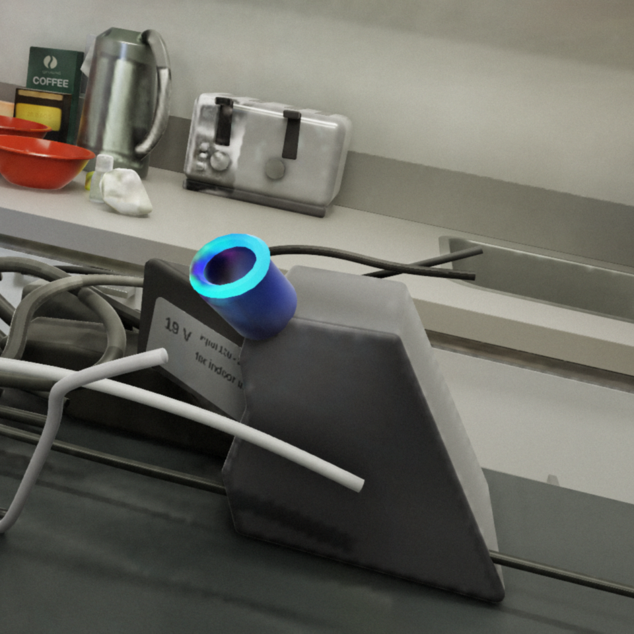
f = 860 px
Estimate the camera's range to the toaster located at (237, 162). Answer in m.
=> Roughly 1.45 m
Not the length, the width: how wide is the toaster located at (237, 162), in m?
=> Roughly 0.18 m
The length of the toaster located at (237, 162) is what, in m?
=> Roughly 0.27 m
